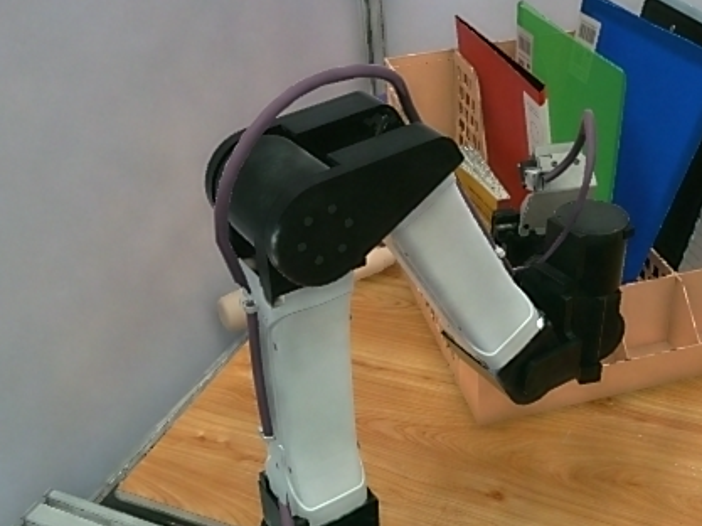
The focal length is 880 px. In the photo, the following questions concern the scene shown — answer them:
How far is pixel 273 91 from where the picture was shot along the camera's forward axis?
1109mm

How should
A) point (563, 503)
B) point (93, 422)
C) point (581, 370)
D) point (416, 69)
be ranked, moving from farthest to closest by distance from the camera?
point (416, 69) → point (93, 422) → point (563, 503) → point (581, 370)

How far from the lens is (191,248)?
1.010 metres

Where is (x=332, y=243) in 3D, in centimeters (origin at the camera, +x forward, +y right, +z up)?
(48.5, -1.0, 1.0)

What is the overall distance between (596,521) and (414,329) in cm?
33.5

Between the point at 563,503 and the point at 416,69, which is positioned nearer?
the point at 563,503

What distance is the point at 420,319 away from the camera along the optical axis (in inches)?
41.16

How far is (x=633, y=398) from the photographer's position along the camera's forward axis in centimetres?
89.5

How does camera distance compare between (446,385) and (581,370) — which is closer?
(581,370)

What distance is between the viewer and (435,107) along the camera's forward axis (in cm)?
104.3

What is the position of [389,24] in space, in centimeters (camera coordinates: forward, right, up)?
(128.4, 5.6, 34.3)

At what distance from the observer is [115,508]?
2.808ft

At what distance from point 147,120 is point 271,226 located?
0.487 meters

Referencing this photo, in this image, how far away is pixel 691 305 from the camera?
0.944m

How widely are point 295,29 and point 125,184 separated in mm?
355

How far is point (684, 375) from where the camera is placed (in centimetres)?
90.9

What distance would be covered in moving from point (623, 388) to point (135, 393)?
0.519 m

